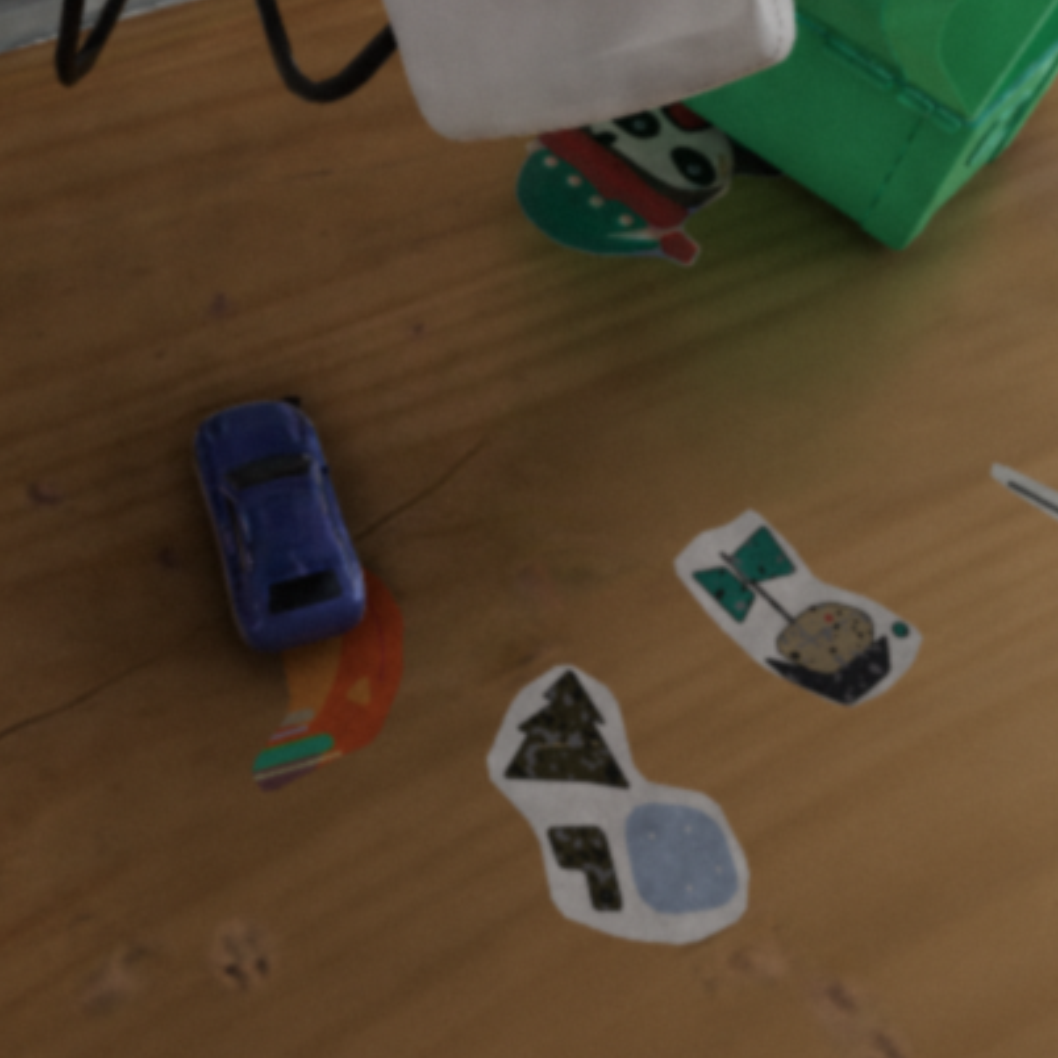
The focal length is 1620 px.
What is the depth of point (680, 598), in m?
0.421
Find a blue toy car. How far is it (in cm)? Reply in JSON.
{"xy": [306, 593], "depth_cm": 39.1}
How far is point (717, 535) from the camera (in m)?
0.433
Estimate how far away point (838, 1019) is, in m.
0.365
